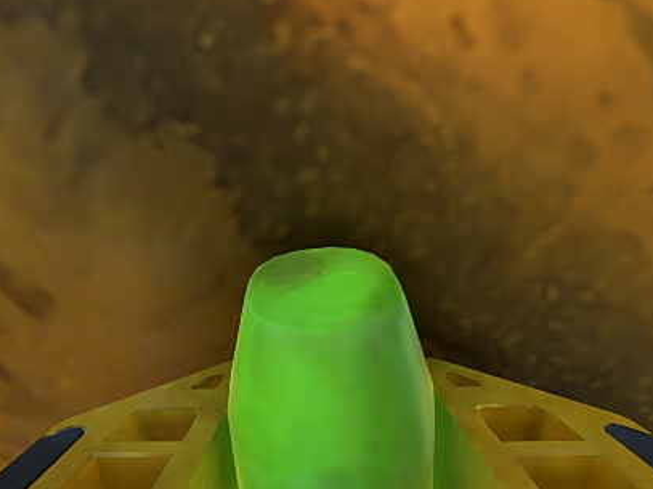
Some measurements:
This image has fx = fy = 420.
* **the spot at [137, 401] depth value:** 72 mm
* **Euclidean distance the spot at [594, 475] to the green handled chisel at pixel [316, 425]:** 37 mm
* **distance camera to the spot at [539, 462]:** 59 mm
* **camera-to-green handled chisel at pixel [316, 425] distance:** 57 mm
* **direct distance the spot at [336, 284]–the spot at [539, 462]:** 35 mm
* **larger camera distance the spot at [445, 372] or the spot at [336, 284]:** the spot at [445, 372]
* **the spot at [594, 475] camera distance:** 60 mm
* **estimated depth of the spot at [499, 395]:** 74 mm
